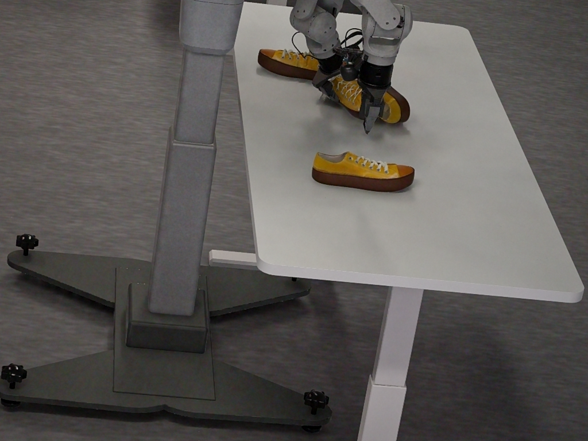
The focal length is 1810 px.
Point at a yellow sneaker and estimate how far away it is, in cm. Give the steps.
Location: (372, 174)
Opposite edges: (312, 164), (413, 178)
Size in pixels = √((413 − 312)² + (178 − 164)²) = 102 px
Physical size ≈ 23.5 cm
Depth = focal length × physical size ÷ size in pixels = 1810 × 23.5 ÷ 102 = 417.0 cm
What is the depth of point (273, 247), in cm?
380.5
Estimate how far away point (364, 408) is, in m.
4.135
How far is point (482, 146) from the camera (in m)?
4.468
